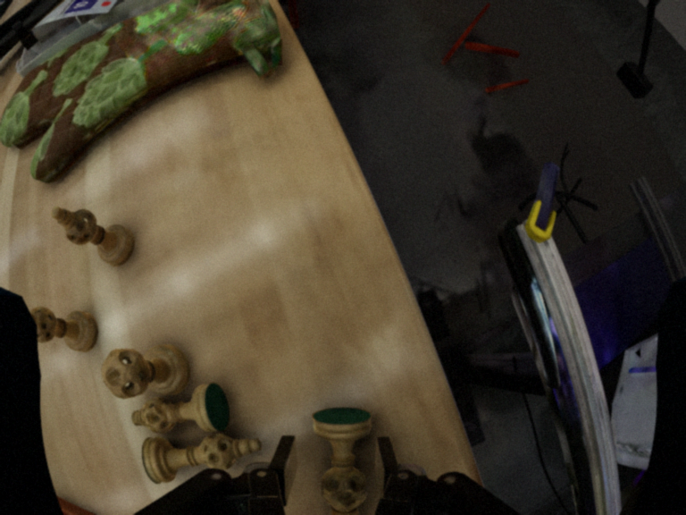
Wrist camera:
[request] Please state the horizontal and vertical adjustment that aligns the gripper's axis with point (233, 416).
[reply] Lining the jaws up with point (233, 416) requires a translation of 0.059 m left and 0.011 m up.
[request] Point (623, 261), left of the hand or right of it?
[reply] Relative to the gripper, point (623, 261) is on the right.
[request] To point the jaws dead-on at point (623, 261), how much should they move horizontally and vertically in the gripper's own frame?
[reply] To center point (623, 261) on the tool axis, the gripper moves 0.380 m right and 0.103 m up.
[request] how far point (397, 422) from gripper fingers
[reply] Point (397, 422) sits 0.039 m from the gripper's fingertips.
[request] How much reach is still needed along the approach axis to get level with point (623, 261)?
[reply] The axial distance from the jaws to point (623, 261) is 0.176 m.
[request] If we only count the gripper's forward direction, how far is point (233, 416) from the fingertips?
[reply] The approach-axis offset between the TCP and point (233, 416) is 0.013 m.
